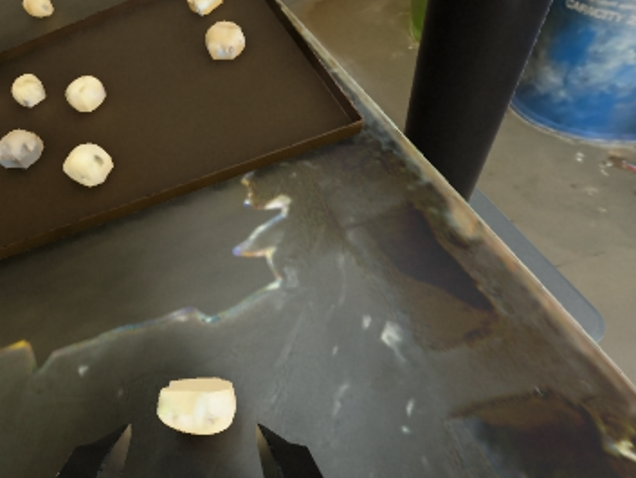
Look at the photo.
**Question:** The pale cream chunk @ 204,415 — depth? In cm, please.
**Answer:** It's roughly 18.8 centimeters from the lens.

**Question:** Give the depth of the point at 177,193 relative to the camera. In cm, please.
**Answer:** I'd estimate 31.7 centimeters.

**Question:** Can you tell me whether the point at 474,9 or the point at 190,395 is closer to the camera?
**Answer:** Should be the point at 190,395.

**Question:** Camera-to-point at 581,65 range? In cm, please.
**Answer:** Somewhere near 151.0 centimeters.

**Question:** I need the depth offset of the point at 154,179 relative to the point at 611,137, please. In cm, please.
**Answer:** I'd say -130.9 centimeters.

